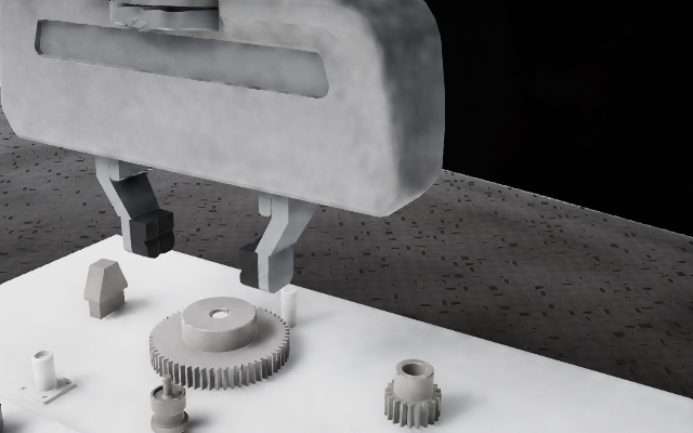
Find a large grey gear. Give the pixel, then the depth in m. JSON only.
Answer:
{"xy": [209, 351], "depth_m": 0.363}

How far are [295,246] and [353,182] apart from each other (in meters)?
0.24

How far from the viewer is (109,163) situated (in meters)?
0.36

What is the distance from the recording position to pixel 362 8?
0.865ft

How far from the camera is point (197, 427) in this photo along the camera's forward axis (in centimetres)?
32.9

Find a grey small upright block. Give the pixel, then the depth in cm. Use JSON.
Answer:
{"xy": [112, 293], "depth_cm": 41.2}

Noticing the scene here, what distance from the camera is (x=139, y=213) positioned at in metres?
0.37

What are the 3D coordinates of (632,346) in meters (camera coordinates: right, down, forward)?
(0.139, 0.063, 0.408)

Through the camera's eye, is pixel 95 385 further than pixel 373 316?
No

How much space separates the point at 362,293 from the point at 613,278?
0.15m

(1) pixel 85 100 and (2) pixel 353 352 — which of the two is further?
(2) pixel 353 352

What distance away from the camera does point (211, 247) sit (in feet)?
1.69

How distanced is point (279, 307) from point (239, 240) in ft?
0.36

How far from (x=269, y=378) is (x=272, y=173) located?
4.15 inches

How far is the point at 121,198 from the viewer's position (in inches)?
14.23

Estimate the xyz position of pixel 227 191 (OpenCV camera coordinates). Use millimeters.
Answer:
(-87, -19, 611)

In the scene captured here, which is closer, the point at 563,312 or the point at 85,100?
the point at 85,100

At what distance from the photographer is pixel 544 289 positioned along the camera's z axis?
467 mm

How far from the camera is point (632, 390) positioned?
1.180 ft

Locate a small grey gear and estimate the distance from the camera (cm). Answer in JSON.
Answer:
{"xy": [403, 406], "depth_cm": 32.8}

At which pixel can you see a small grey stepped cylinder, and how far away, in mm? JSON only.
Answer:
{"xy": [174, 396], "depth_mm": 324}
